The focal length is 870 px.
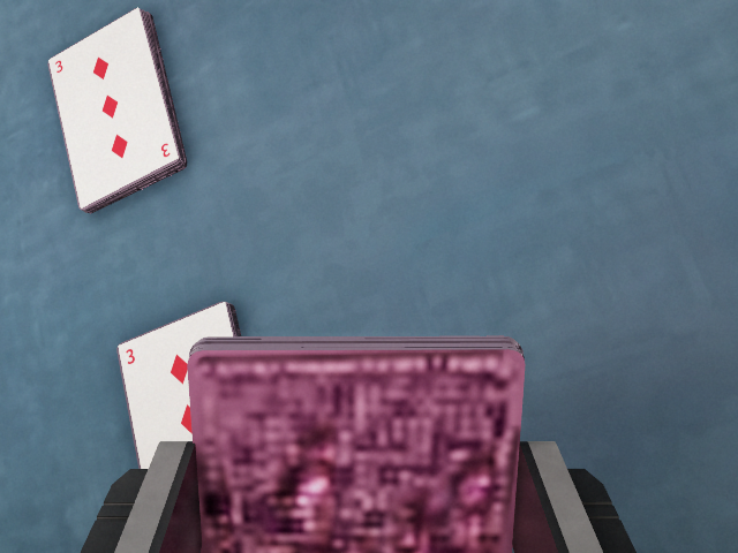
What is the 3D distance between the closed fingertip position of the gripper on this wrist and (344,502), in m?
0.003

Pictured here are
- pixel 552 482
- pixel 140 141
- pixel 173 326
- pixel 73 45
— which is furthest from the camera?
pixel 73 45

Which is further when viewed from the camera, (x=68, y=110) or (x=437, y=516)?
(x=68, y=110)

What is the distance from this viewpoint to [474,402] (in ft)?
0.510

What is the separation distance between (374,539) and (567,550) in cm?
4.6

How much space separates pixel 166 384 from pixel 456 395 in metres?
0.248

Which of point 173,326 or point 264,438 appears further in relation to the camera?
point 173,326

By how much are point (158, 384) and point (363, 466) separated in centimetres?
23.9

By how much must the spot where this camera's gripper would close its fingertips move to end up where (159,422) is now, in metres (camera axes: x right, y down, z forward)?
(-0.088, 0.023, 0.213)

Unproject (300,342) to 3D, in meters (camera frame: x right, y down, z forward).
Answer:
(-0.012, 0.012, 0.154)

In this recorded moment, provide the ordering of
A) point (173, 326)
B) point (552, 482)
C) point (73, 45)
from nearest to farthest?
point (552, 482) → point (173, 326) → point (73, 45)

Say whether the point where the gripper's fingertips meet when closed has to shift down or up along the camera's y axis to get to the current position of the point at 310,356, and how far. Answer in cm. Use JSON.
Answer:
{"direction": "up", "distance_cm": 2.6}

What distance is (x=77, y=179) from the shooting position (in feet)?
1.383

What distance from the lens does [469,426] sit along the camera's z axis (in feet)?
0.515

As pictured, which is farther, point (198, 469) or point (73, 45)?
point (73, 45)

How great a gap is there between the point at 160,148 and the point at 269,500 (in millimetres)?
278

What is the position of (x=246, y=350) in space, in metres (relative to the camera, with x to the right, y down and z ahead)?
(-0.021, 0.013, 0.151)

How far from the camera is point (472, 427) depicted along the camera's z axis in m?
0.157

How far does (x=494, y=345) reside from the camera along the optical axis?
6.05 inches

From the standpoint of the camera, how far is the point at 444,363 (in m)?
0.153

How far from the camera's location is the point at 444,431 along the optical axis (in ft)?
0.516

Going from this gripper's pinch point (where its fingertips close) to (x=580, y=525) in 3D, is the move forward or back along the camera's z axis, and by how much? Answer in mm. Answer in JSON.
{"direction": "back", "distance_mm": 28}

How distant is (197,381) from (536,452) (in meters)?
0.061

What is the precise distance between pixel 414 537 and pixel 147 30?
0.334 meters

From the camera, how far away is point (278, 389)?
0.154 metres

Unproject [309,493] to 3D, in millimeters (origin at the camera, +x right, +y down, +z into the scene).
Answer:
(-11, 40, 161)

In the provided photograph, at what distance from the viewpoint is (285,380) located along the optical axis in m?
0.153
